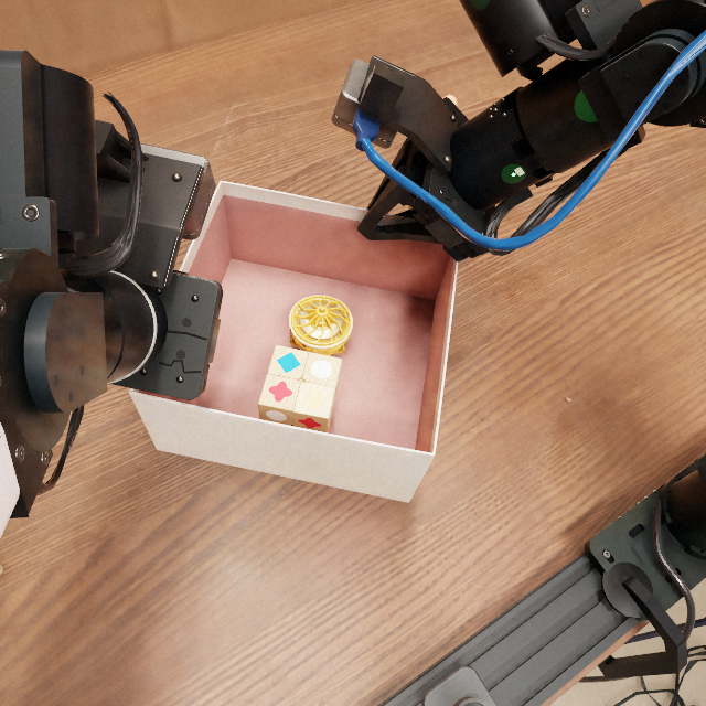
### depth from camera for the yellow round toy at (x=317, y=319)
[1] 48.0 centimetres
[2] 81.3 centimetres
[1]

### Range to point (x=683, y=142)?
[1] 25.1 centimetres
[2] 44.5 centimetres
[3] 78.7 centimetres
[3]

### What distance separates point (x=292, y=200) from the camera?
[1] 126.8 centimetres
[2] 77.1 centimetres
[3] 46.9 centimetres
[3]

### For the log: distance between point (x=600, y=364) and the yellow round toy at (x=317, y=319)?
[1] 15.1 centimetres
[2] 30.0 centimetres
[2]

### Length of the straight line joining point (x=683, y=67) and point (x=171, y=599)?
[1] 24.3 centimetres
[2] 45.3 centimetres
[2]

